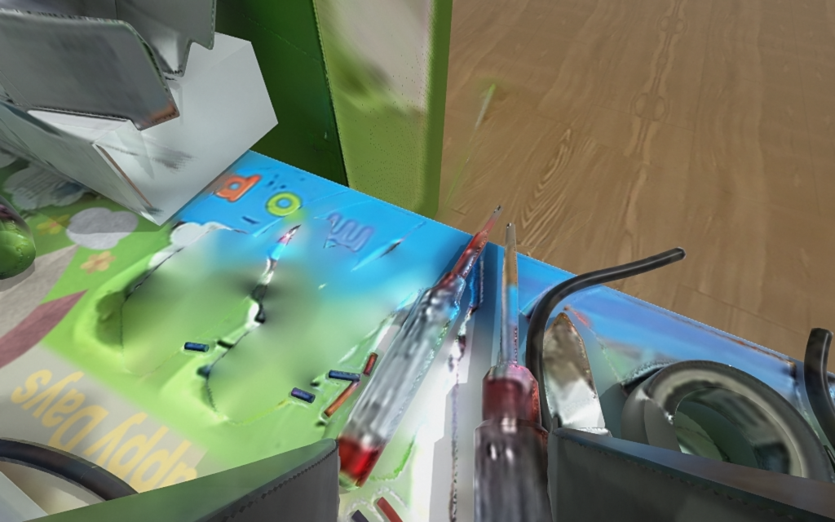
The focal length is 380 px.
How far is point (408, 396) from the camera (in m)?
0.127
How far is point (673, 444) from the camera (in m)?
0.116
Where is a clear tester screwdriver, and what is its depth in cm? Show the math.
Pixel: (423, 324)
Edge pixels: (398, 333), (436, 354)
Span in pixels = sqrt((436 - 398)**2 + (354 - 333)**2) = 43 px
Actual span ~ 1.6 cm
Depth = focal length * actual span / span in pixels = 380 * 1.6 / 43 = 14.1 cm
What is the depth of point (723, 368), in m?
0.130
